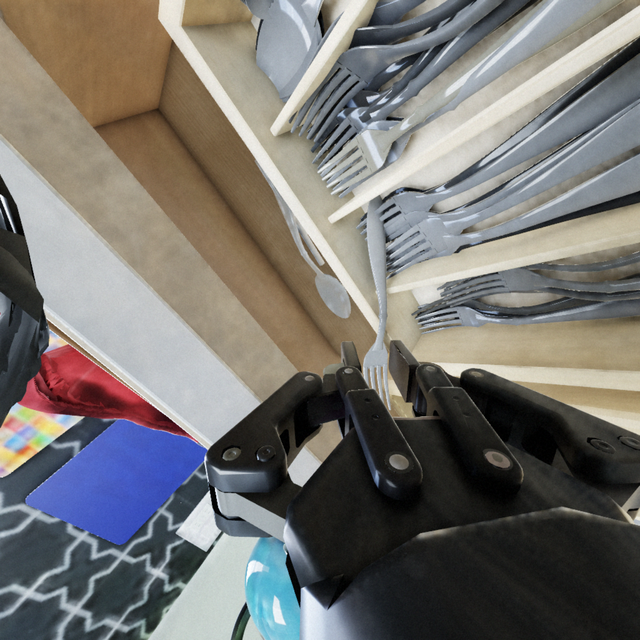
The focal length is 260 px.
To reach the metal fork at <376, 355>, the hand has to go right.
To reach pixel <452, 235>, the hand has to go right.
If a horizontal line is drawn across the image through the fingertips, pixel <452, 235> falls above it.
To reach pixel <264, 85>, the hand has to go left.
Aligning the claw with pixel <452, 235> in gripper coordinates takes 0.054 meters to the right and 0.073 meters up.
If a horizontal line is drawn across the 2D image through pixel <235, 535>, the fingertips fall above it.
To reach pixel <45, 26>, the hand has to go left.
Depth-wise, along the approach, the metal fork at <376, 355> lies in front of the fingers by 0.045 meters.
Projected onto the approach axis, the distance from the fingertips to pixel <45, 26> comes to 0.055 meters.
